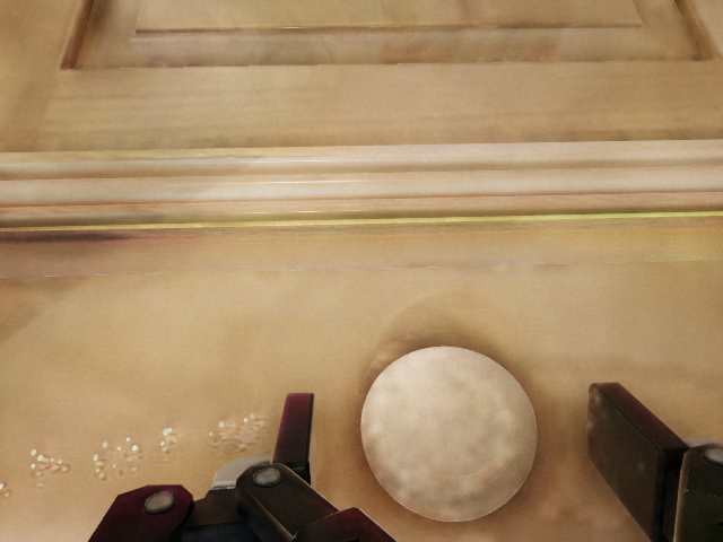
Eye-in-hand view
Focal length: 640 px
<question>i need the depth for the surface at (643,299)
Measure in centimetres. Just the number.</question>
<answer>20.2</answer>
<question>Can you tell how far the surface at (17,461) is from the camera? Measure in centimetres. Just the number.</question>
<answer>17.3</answer>
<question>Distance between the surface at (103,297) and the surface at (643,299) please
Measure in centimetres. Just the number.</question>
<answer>17.0</answer>
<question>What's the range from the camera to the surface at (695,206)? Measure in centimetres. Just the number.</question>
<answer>22.9</answer>
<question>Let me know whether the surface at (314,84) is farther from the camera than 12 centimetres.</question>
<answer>Yep</answer>
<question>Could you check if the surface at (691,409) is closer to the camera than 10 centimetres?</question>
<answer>Nope</answer>
